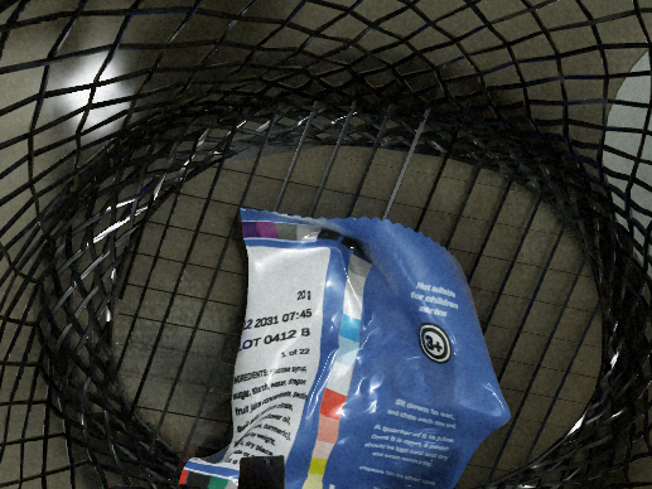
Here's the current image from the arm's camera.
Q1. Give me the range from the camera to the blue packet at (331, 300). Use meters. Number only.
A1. 0.239

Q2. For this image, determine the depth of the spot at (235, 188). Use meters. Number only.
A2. 0.244

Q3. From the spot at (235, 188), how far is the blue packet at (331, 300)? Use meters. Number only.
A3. 0.036

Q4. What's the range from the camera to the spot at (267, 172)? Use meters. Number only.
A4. 0.243

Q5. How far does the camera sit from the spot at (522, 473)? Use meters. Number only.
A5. 0.258

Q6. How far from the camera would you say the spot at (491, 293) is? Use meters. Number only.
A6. 0.252

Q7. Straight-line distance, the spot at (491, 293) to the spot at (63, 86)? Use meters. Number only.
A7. 0.117

